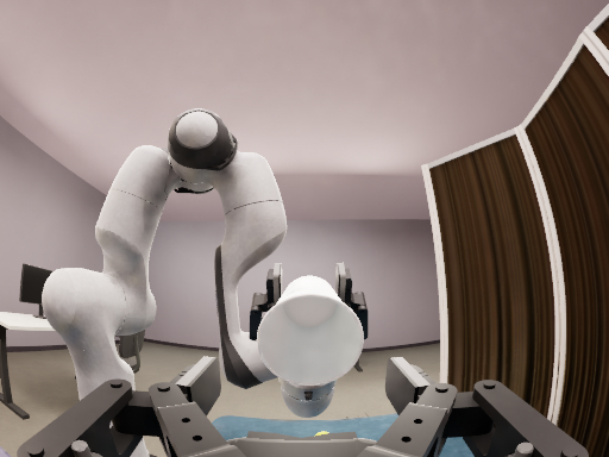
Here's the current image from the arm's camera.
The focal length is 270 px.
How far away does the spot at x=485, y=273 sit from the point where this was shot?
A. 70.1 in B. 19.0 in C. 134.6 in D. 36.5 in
D.
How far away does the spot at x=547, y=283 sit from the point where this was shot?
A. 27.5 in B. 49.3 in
A.
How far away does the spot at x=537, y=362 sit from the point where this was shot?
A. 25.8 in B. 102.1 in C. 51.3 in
A.
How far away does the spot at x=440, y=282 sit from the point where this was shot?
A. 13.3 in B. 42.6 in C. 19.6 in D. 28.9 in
B.
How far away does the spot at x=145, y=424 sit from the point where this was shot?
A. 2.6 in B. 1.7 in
A.
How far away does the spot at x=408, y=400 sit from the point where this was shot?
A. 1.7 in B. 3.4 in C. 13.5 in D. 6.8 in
B.
